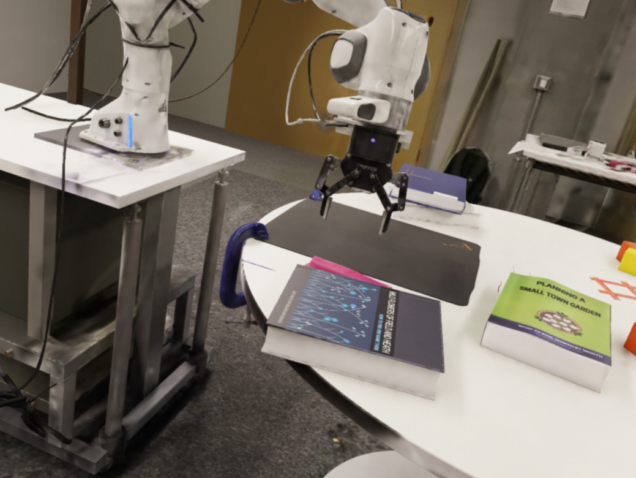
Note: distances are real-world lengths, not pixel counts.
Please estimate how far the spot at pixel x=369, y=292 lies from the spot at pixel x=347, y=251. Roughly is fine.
Best guess: 0.27 m.
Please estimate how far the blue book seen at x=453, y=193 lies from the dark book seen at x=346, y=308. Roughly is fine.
Best guess: 0.71 m.
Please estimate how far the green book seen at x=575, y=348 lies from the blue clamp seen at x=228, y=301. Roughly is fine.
Best guess: 0.61 m.
